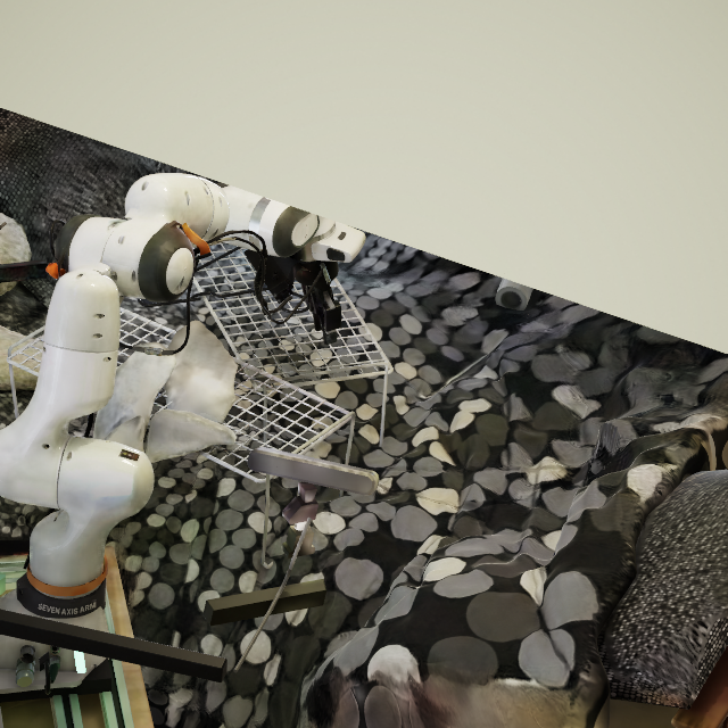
Along the camera's viewing axis, the wire shelf located at (346, 416) is 4.3 m out.
In this image, the depth of the white wire rack located at (226, 336) is roughly 4.5 m.
The distance of the wire shelf located at (346, 416) from the white wire rack located at (226, 336) is about 0.4 m.
Looking at the point at (355, 353) and the point at (667, 704), the one further back is the point at (355, 353).
From where the picture was taken, the point at (54, 365) is about 3.7 m away.
The distance from the point at (609, 470) to the point at (697, 567) is 0.4 m.
